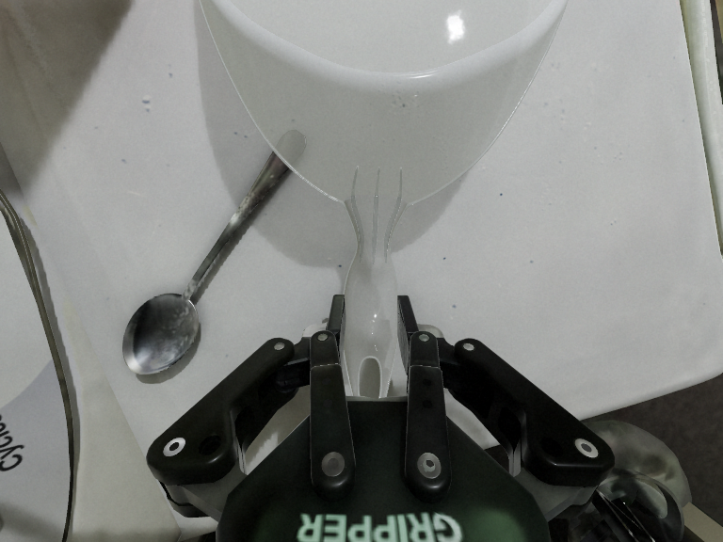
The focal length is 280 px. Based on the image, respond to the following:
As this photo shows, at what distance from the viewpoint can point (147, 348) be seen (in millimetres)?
182

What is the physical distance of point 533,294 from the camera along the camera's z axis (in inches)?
7.57

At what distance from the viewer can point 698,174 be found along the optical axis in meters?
0.191

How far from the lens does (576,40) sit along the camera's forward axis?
178mm

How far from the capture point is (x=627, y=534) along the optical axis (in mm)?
796

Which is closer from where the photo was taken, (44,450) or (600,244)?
(44,450)

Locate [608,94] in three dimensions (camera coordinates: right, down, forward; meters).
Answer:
(0.162, -0.116, 0.181)

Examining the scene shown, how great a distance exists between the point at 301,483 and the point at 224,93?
0.211 m

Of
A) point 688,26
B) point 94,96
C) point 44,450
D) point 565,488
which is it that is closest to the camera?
point 565,488

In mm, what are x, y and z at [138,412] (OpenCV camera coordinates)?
(-157, 100, 195)

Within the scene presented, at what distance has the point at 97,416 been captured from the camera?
0.180 meters

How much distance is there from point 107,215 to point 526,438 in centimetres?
25.4

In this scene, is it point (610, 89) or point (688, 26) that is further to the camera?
point (688, 26)

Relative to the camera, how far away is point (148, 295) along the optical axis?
0.187m

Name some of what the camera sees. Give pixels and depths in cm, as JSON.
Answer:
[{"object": "metal spoon", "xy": [168, 318], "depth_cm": 18.6}]

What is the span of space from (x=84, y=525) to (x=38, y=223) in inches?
7.32

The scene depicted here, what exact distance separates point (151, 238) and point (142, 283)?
31 mm

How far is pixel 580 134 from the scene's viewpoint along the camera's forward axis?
183 mm
